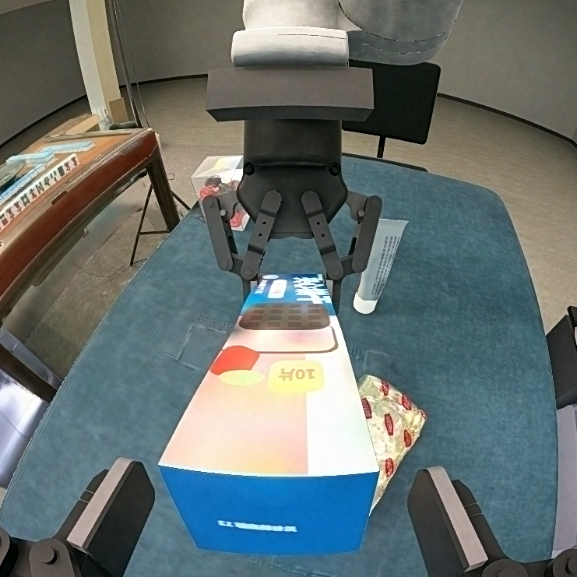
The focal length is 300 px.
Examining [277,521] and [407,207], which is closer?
[277,521]

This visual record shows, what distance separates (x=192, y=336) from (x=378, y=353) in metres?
0.253

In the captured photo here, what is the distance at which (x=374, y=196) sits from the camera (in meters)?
0.209

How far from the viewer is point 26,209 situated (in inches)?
26.52

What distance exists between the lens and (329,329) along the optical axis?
0.145 m

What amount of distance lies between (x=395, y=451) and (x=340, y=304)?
0.750ft

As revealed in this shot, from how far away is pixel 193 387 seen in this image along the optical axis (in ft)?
1.169

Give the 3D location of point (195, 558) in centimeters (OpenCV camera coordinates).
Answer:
(-10.1, 28.8, 22.1)

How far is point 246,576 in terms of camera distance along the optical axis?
21.1cm

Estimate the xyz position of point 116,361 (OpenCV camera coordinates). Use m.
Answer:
(-0.245, 0.107, 0.375)

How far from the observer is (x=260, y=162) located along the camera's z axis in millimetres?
192

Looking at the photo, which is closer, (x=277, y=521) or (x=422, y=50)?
(x=277, y=521)

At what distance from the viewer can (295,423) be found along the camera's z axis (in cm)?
7.9

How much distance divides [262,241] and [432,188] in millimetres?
603

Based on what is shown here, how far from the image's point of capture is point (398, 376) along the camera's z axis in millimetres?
359

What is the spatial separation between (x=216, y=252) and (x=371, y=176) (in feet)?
1.885

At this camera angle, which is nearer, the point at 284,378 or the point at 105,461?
the point at 284,378

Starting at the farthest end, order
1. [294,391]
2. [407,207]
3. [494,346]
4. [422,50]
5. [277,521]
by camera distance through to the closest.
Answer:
[407,207] → [494,346] → [422,50] → [294,391] → [277,521]

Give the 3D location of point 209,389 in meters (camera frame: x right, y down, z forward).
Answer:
(-0.026, 0.034, 0.095)

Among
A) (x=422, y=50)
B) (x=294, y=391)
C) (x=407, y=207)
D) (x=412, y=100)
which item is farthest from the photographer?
(x=412, y=100)

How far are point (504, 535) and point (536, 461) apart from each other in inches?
4.27

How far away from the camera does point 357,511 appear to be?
0.065 m

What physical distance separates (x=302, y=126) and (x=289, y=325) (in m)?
0.125
